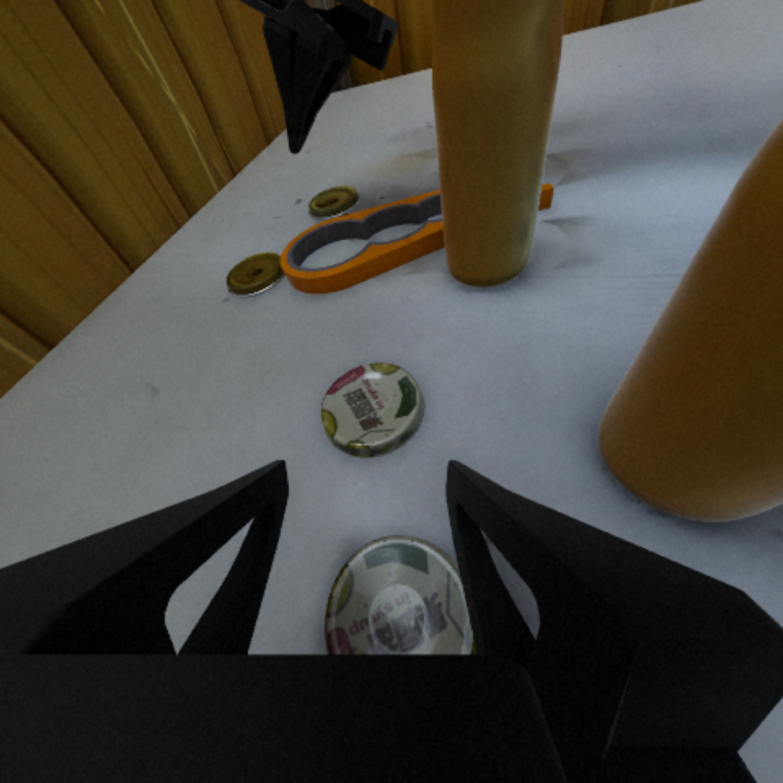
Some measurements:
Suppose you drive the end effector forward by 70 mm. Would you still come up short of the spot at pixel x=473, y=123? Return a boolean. True
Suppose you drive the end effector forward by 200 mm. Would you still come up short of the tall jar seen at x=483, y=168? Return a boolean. False
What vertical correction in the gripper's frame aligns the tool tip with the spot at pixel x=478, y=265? 6.6 cm up.
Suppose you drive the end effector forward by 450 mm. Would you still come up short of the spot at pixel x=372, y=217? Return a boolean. False
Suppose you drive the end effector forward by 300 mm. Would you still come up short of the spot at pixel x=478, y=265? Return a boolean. False
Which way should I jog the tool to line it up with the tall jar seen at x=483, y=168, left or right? Right.
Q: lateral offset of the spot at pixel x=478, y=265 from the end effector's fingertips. 6.7 cm to the right.
